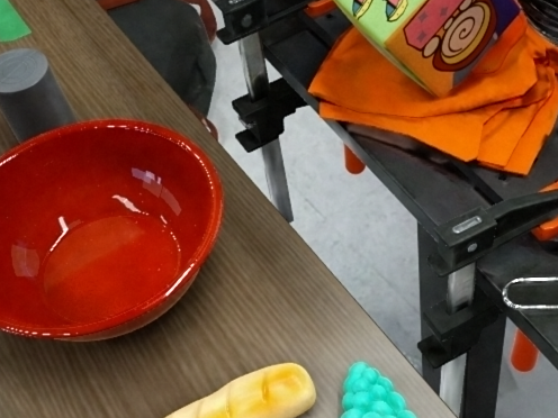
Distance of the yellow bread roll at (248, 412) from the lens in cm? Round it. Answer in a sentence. The camera is separated from the yellow bread roll at (248, 412) by 44 centimetres.
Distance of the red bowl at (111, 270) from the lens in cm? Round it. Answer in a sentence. The camera is separated from the red bowl at (111, 270) by 53 centimetres.
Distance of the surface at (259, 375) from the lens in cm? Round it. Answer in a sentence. The camera is separated from the surface at (259, 375) by 45 centimetres.
